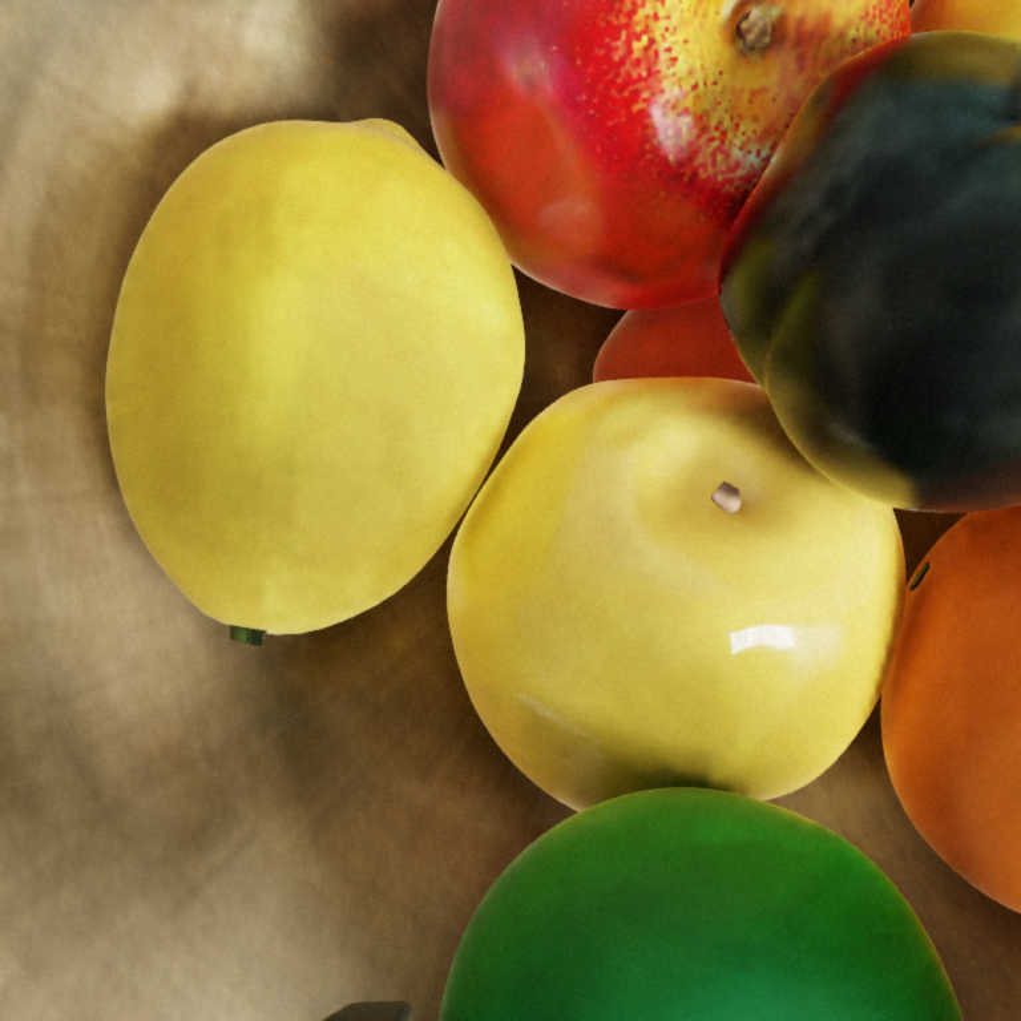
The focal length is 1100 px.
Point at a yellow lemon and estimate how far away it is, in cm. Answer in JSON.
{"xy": [267, 386], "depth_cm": 15.6}
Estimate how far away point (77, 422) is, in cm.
19.5
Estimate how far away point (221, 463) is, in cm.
15.9
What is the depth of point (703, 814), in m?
0.151
